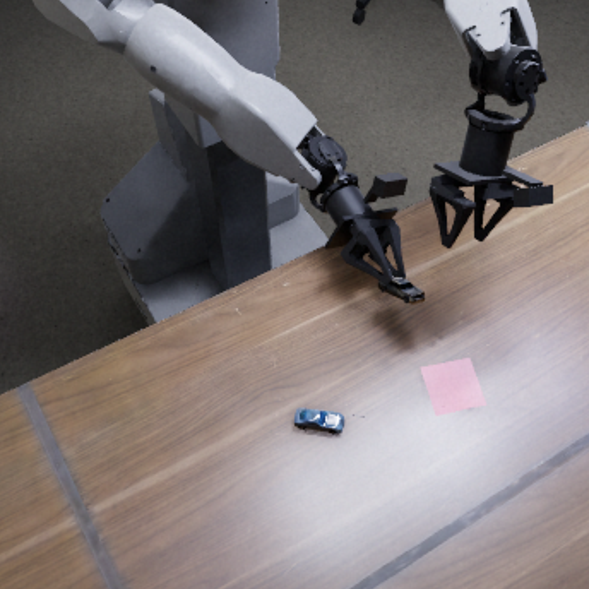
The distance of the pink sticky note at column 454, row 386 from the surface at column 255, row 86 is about fifty-one centimetres.
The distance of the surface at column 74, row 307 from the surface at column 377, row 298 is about one hundred twenty-eight centimetres.
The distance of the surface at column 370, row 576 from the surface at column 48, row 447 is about forty-six centimetres.
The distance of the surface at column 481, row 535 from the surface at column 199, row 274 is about one hundred fifteen centimetres.
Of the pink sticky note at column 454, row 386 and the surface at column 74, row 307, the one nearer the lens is the pink sticky note at column 454, row 386.
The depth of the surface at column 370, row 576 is ninety centimetres.
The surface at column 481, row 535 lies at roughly ninety-two centimetres from the camera.
